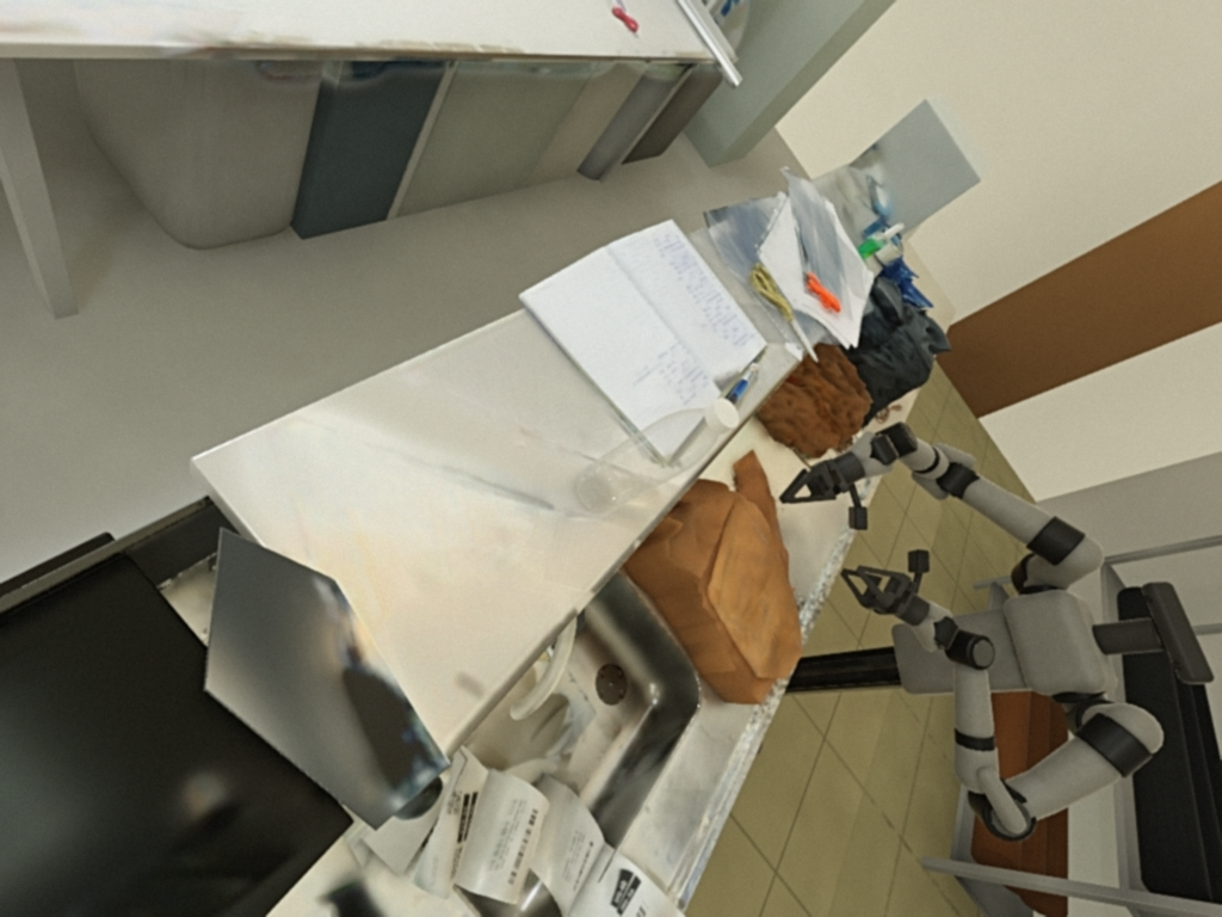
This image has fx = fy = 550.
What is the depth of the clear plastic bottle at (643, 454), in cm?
55.9
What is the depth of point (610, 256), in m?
0.834
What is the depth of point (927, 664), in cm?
132.5
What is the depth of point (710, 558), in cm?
89.8
